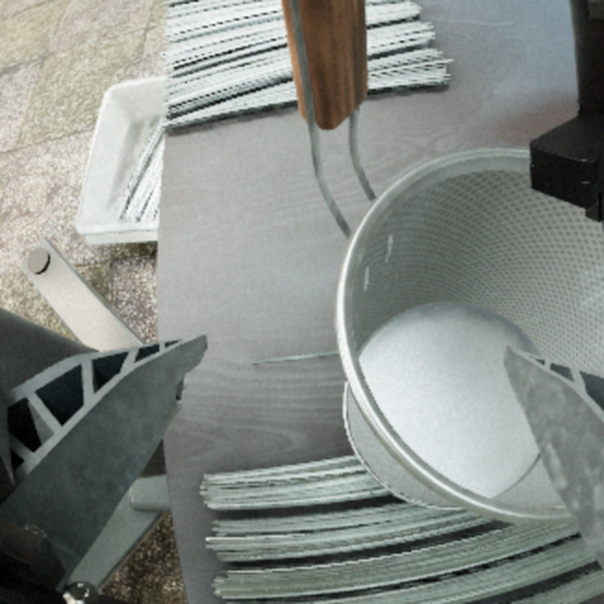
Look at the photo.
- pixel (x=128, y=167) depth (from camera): 104 centimeters
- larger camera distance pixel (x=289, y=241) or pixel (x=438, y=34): pixel (x=438, y=34)
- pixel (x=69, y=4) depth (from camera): 132 centimeters
